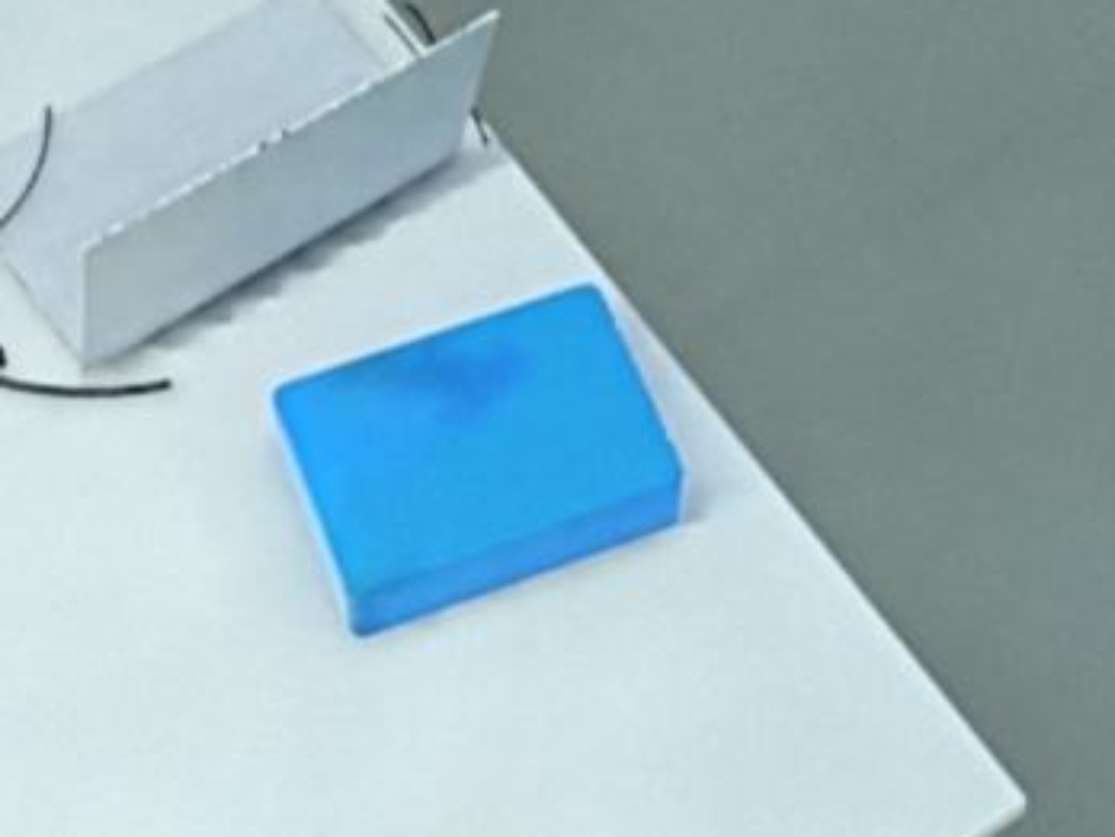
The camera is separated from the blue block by 2.4 m.
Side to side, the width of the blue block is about 0.3 m.
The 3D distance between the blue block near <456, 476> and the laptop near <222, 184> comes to 0.3 m.
